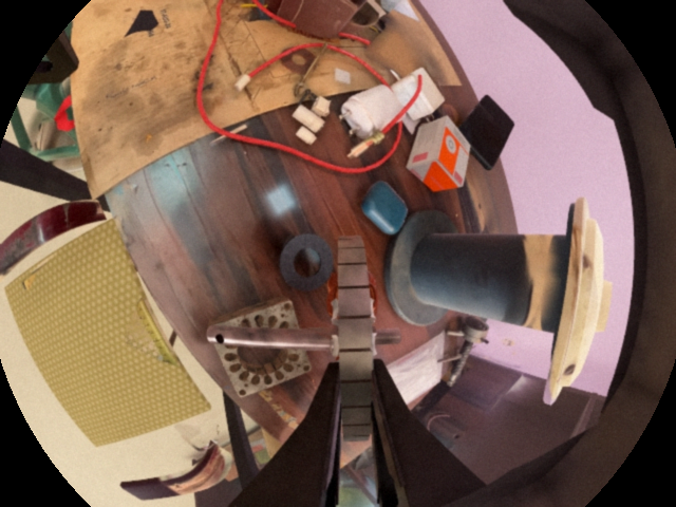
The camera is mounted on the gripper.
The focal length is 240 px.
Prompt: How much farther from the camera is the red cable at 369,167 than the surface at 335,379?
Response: 6.5 inches

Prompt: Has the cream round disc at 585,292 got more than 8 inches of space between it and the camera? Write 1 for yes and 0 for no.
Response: 0

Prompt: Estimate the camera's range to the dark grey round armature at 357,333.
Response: 3.4 inches

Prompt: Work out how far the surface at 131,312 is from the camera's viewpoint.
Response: 13.9 inches

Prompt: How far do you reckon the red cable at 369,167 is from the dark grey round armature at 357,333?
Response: 7.8 inches

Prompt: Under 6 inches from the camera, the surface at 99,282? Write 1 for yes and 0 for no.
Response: 0

